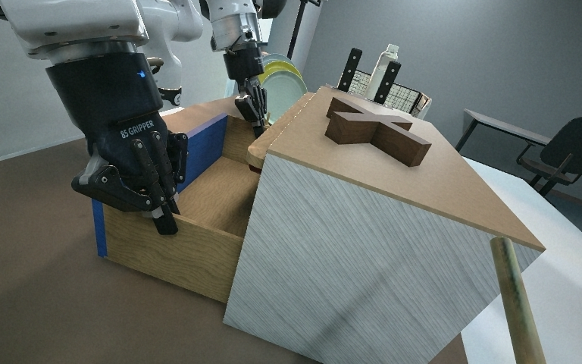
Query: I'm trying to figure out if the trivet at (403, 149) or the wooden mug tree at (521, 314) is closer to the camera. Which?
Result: Checking the trivet at (403, 149) against the wooden mug tree at (521, 314), the one with less depth is the wooden mug tree.
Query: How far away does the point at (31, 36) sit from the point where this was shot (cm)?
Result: The point at (31, 36) sits 15 cm from the camera.
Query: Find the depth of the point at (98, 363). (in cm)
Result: The picture puts the point at (98, 363) at a depth of 27 cm.
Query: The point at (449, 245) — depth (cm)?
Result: The point at (449, 245) lies at roughly 22 cm from the camera.
